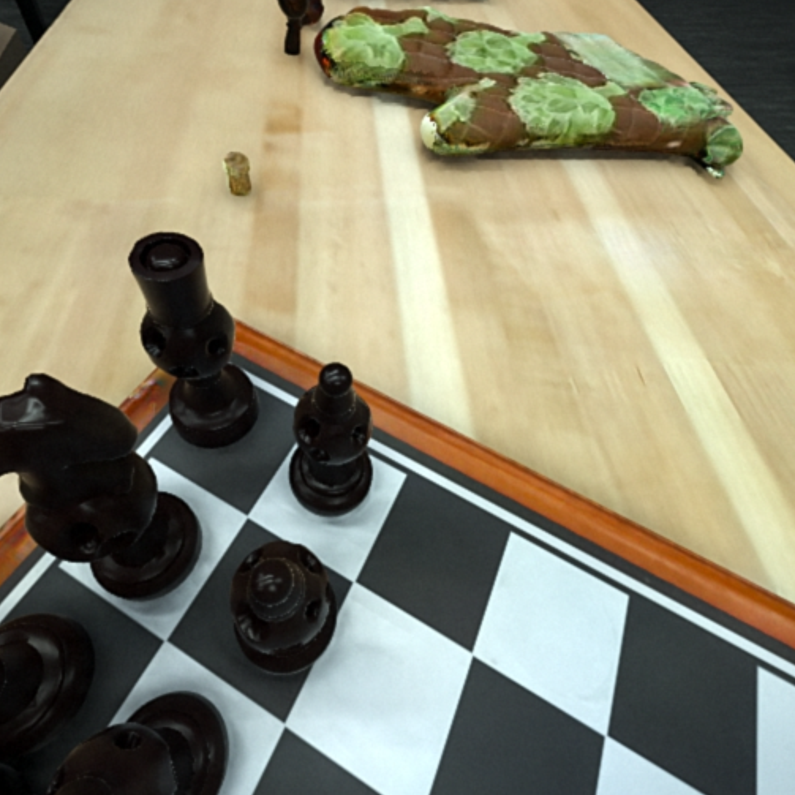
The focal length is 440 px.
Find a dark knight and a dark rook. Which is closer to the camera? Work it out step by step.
Dark knight: at (81, 444), depth ≈ 7.2 cm
Dark rook: at (222, 395), depth ≈ 14.8 cm
Compare the depths: 7.2 < 14.8
Closer to the camera: dark knight
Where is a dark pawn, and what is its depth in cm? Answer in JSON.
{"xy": [286, 623], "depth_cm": 8.4}
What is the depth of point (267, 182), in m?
0.274
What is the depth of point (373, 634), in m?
0.131
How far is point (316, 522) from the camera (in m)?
0.147
